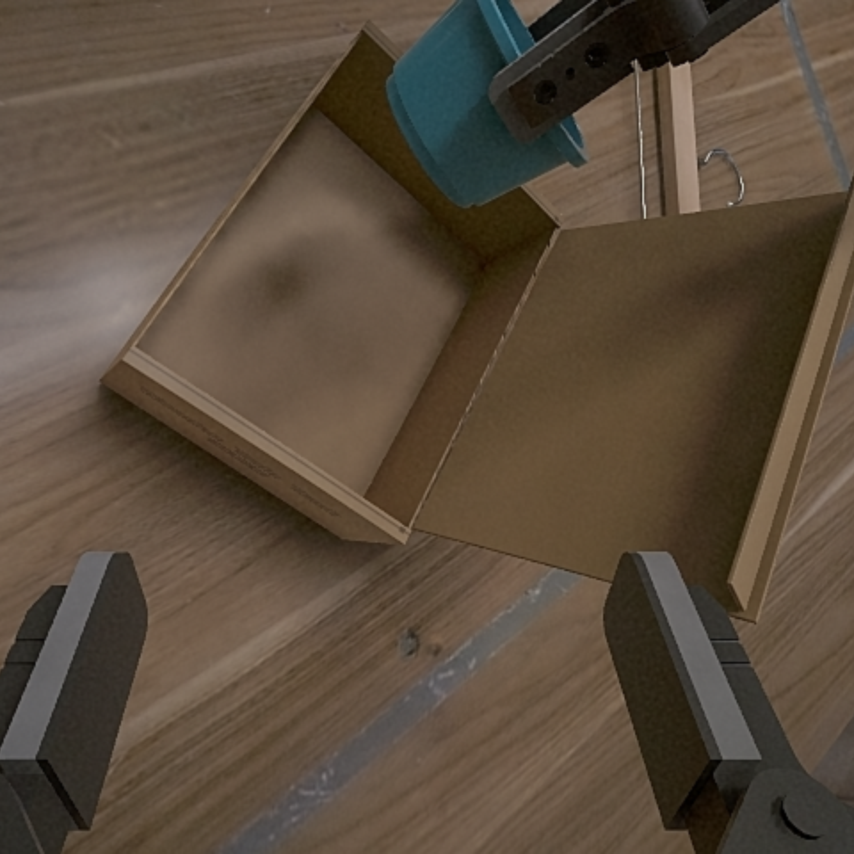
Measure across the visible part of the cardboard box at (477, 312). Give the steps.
Real span ≈ 28.4 cm
Opposite edges: (203, 238), (821, 405)
Apparent span = √((821 - 203)² + (405 - 238)²) = 640 px
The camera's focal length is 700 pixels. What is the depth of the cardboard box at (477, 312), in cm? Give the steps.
Depth = focal length × real span / apparent span = 700 × 28.4 / 640 = 31.1 cm
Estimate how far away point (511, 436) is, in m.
0.319
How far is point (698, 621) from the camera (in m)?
0.106
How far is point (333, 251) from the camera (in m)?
0.390
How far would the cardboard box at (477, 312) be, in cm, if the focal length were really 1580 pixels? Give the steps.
Depth = focal length × real span / apparent span = 1580 × 28.4 / 640 = 70.1 cm
